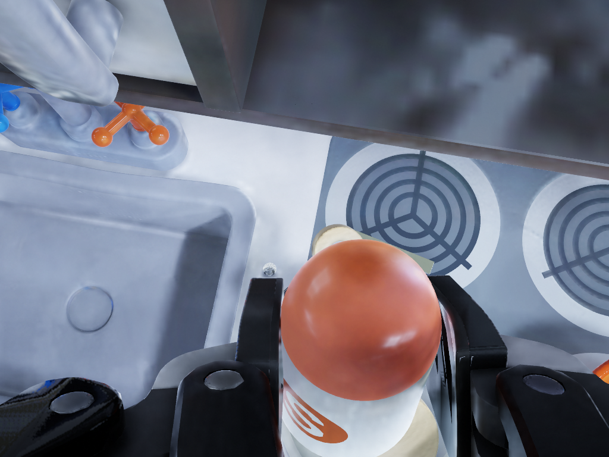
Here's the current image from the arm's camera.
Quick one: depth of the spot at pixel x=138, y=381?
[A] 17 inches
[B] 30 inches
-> [A] 17 inches
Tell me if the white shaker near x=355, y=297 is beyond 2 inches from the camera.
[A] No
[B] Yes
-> [B] Yes
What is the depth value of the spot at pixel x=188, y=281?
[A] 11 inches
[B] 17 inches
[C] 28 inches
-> [B] 17 inches
